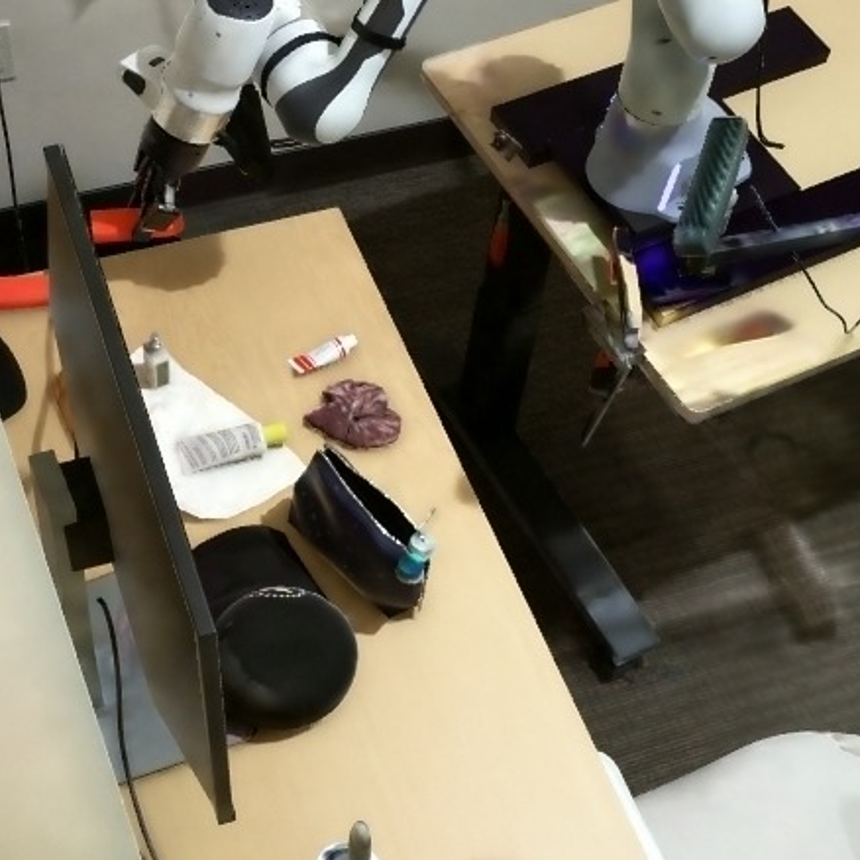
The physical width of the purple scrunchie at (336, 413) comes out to 0.10 metres.
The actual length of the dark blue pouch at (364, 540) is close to 0.19 metres.
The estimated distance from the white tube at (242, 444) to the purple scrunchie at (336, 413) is 0.12 metres.
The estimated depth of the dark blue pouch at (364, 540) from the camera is 1.86 metres.
